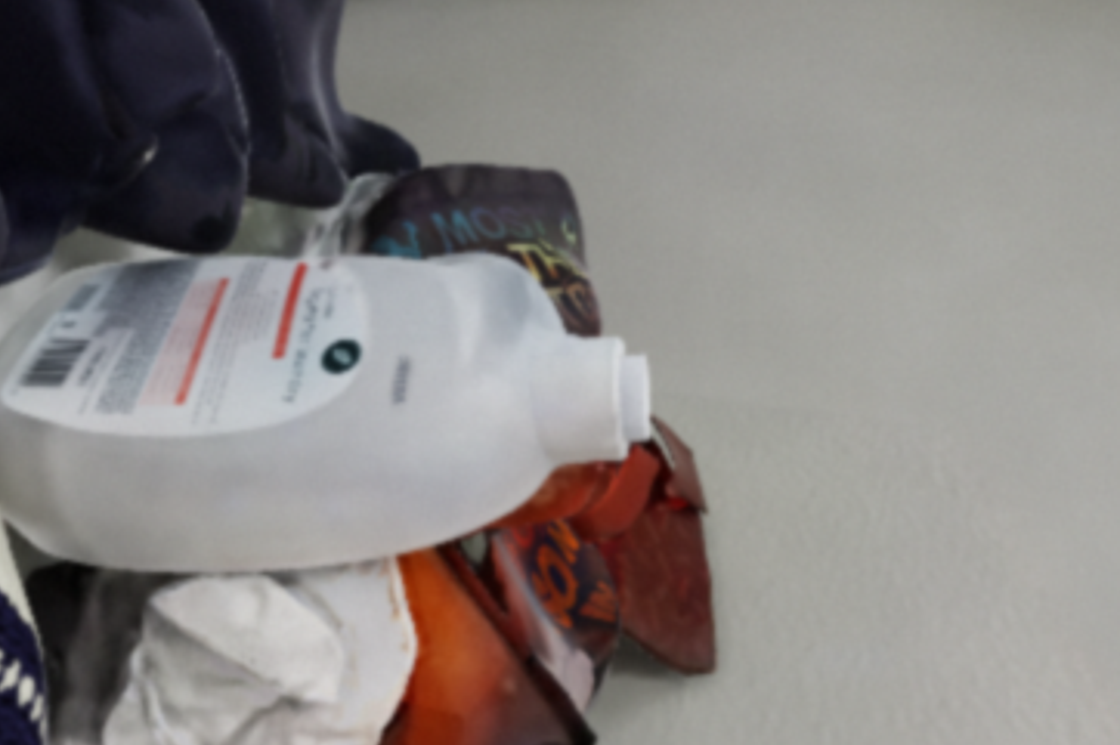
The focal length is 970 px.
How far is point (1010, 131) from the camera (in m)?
1.38
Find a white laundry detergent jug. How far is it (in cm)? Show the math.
Position in the image: (447, 415)
Endpoints: (303, 259), (306, 568)
Span in pixels = sqrt((306 - 303)**2 + (568 - 259)**2) = 309 px
Actual span ~ 13.9 cm
Depth = focal length * actual span / span in pixels = 970 * 13.9 / 309 = 43.6 cm
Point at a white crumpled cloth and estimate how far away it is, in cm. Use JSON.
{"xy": [320, 675], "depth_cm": 42.1}
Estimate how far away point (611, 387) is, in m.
0.43
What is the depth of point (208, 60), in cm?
42.7
